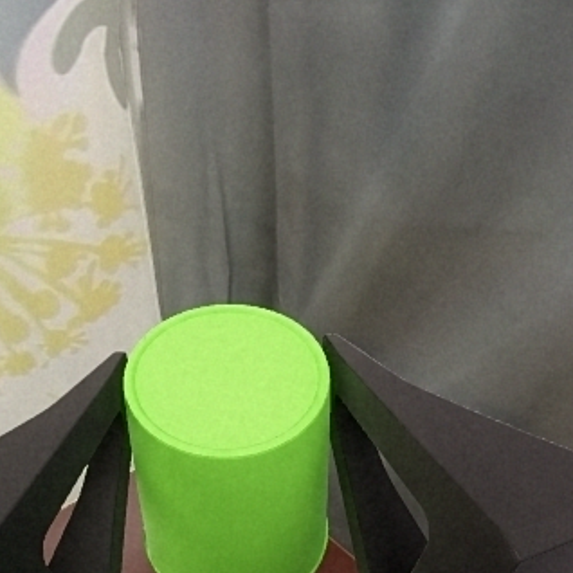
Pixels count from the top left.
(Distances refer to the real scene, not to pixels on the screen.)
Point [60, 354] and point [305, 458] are 36cm apart.
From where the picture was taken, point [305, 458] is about 9cm away.
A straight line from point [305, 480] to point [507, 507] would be 6cm long.
